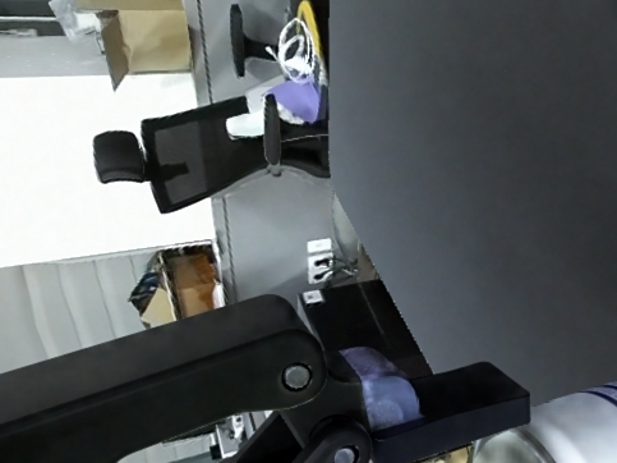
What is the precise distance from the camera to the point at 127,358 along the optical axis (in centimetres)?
11.7

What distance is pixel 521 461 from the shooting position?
137 mm

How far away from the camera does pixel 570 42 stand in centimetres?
35.7

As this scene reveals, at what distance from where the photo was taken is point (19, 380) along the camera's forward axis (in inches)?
4.72

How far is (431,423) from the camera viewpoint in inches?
4.81

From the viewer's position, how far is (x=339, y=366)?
0.13m

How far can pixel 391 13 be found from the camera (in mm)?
629

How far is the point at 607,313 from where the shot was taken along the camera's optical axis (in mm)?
349

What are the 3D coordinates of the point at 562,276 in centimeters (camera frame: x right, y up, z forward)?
(17.2, -3.0, 39.3)

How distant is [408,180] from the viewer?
0.65 metres

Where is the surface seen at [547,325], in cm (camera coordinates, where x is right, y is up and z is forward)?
(17.3, -6.7, 41.9)
